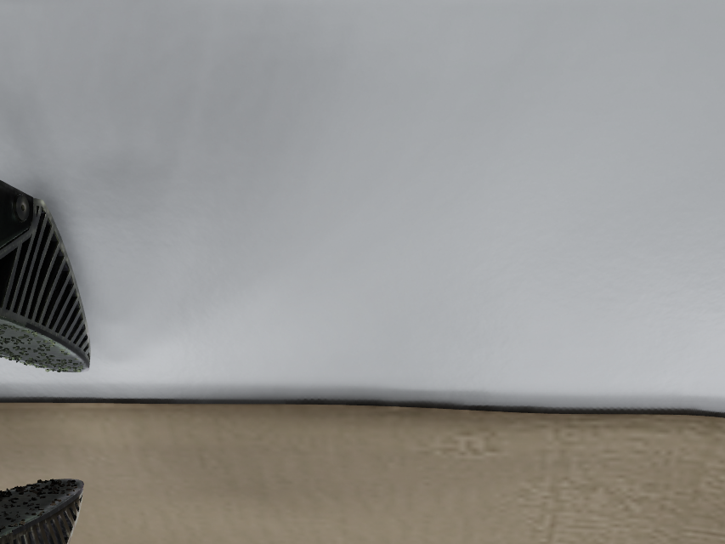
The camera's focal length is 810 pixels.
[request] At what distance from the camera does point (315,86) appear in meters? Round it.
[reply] 0.16
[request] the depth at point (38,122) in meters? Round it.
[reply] 0.17
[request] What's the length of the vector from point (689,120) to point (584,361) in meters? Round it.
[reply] 0.06
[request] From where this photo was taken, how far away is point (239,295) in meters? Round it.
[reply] 0.19
